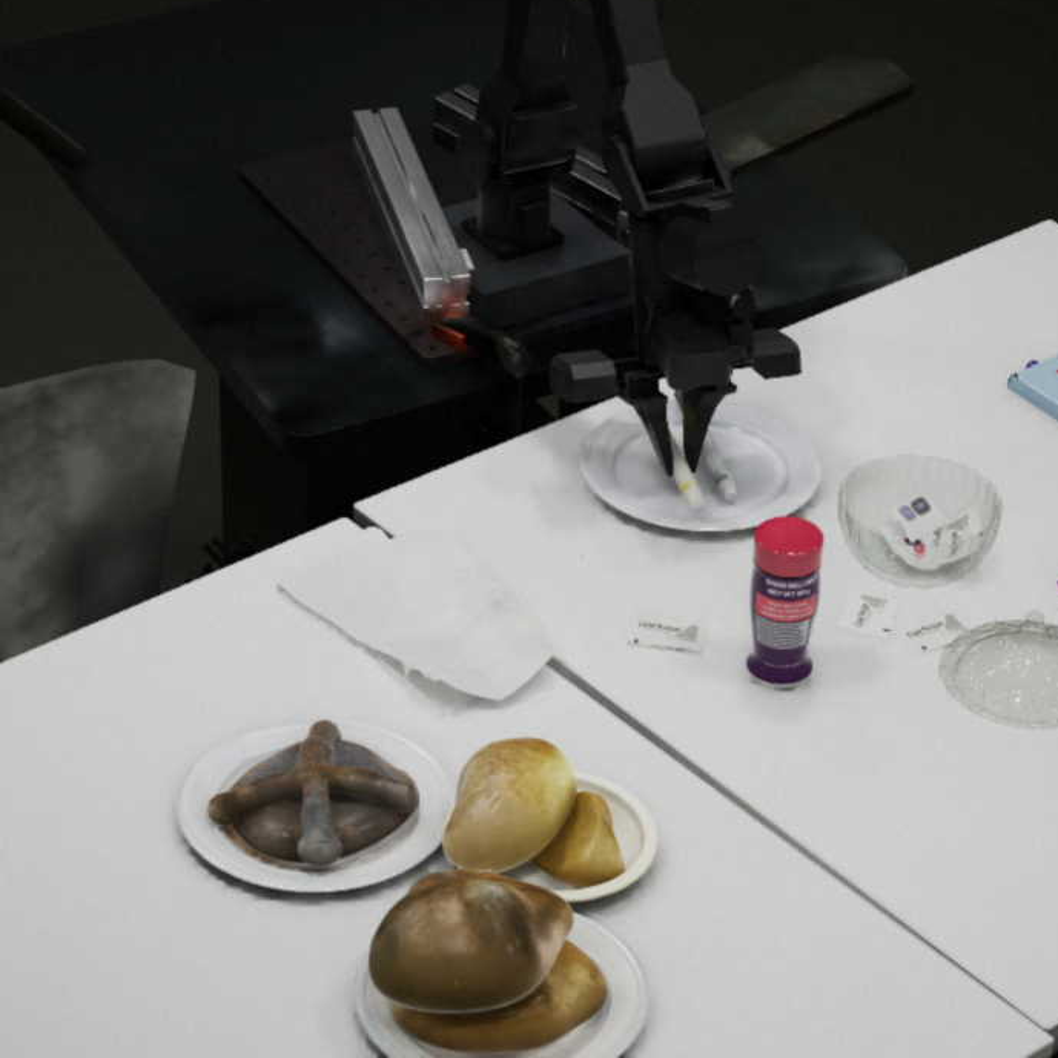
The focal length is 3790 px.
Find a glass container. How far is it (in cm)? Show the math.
Position in the image: (955, 484)
Edge pixels: (838, 522), (999, 522)
Size in pixels = 999 - 838 = 161 px
Real size ≈ 12.0 cm
Distance = focal length * real size / size in pixels = 3790 * 12.0 / 161 = 282.5 cm
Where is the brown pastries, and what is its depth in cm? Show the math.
Position in the image: (427, 955)
Edge pixels: (382, 919), (549, 969)
Size in pixels = sqrt((549 - 382)^2 + (969 - 919)^2) = 174 px
Real size ≈ 11.1 cm
Distance = focal length * real size / size in pixels = 3790 * 11.1 / 174 = 241.8 cm
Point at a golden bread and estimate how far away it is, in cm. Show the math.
Position in the image: (512, 808)
Edge pixels: (457, 792), (565, 821)
Size in pixels = sqrt((565 - 457)^2 + (821 - 792)^2) = 112 px
Real size ≈ 7.4 cm
Distance = focal length * real size / size in pixels = 3790 * 7.4 / 112 = 250.4 cm
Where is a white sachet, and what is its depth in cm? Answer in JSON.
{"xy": [932, 631], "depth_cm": 279.8}
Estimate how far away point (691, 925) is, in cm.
251.4
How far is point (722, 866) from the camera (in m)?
2.566
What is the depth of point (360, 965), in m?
2.453
